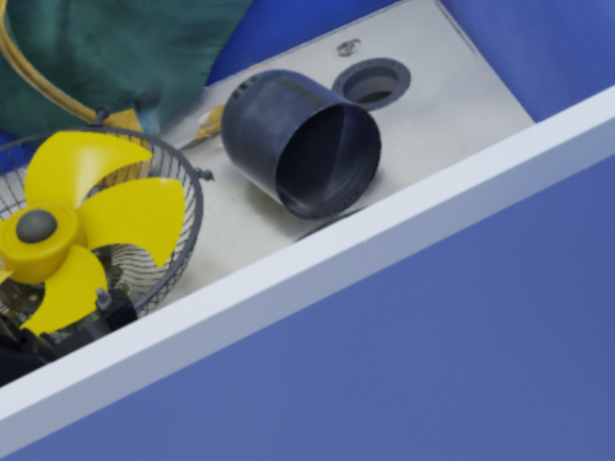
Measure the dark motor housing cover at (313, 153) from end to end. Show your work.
True size ≈ 14.8 cm
Endpoints: (226, 103), (369, 185)
Size in pixels = √((369 − 226)² + (185 − 103)²) = 165 px
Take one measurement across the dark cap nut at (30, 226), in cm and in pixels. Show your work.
True size ≈ 3.6 cm
Endpoints: (15, 226), (58, 226)
Size in pixels = 58 − 15 = 43 px
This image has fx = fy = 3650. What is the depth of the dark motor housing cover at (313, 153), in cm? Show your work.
Depth = focal length × true size / size in pixels = 3650 × 14.8 / 165 = 327.4 cm
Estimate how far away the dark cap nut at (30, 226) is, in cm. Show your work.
Depth = focal length × true size / size in pixels = 3650 × 3.6 / 43 = 305.6 cm
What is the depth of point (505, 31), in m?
3.244
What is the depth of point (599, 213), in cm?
253.7
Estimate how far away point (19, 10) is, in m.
3.317
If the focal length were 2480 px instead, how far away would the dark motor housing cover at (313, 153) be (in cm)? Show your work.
Depth = focal length × true size / size in pixels = 2480 × 14.8 / 165 = 222.4 cm
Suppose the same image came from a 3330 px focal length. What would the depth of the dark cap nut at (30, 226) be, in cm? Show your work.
Depth = focal length × true size / size in pixels = 3330 × 3.6 / 43 = 278.8 cm
